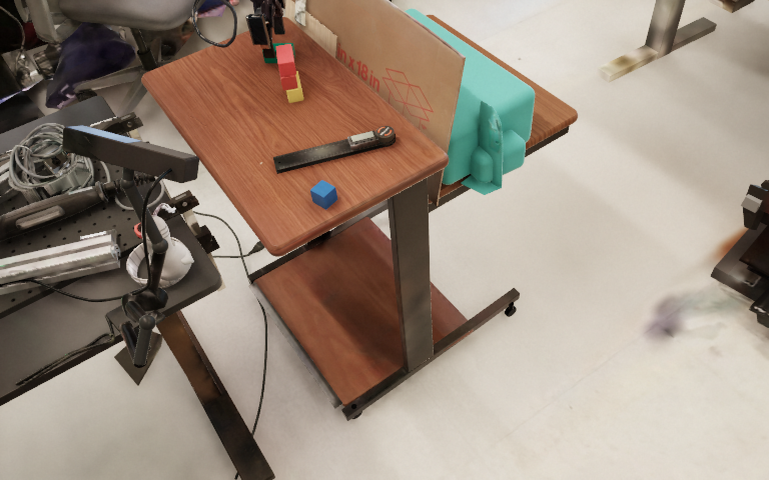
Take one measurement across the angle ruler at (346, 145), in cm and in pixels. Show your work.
True size ~ 21.4 cm
Endpoints: (274, 163), (394, 134)
Size in pixels = sqrt((394 - 274)**2 + (163 - 134)**2) = 123 px
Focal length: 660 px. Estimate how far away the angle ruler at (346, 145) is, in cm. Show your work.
Distance = focal length * true size / size in pixels = 660 * 21.4 / 123 = 114.8 cm
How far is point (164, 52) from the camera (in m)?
2.695
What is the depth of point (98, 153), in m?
0.802
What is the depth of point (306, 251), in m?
1.908
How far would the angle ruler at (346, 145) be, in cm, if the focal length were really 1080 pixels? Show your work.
Distance = focal length * true size / size in pixels = 1080 * 21.4 / 123 = 187.9 cm
